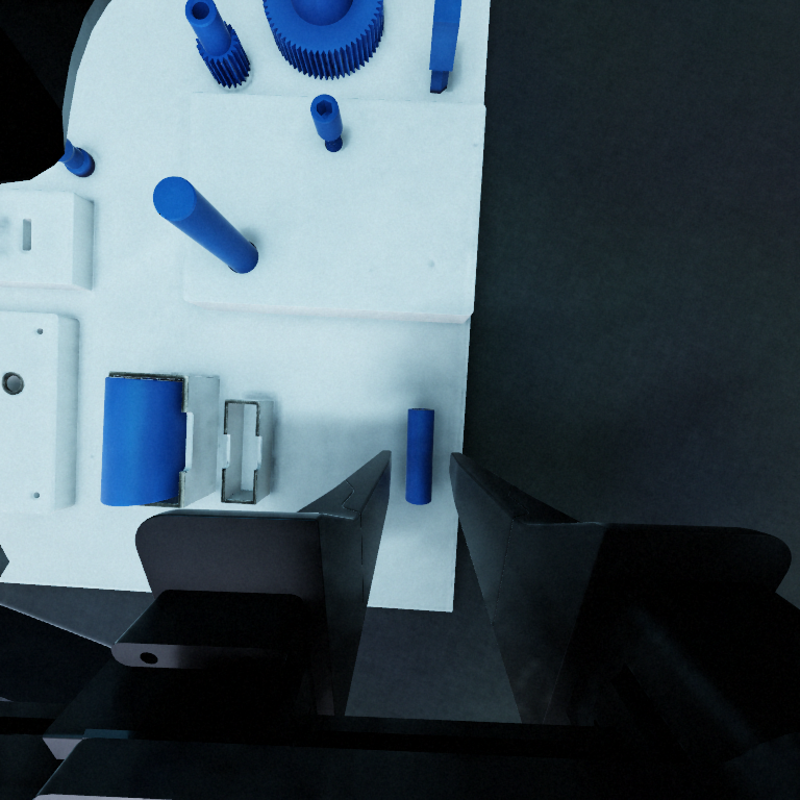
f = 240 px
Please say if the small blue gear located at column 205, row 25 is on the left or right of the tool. left
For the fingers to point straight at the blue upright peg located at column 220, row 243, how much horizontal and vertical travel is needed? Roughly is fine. 0.09 meters left, then 0.09 meters up
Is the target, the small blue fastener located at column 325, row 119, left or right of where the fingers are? left
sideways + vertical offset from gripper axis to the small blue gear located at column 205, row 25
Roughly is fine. 0.10 meters left, then 0.20 meters up
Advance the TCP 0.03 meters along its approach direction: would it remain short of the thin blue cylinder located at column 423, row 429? no
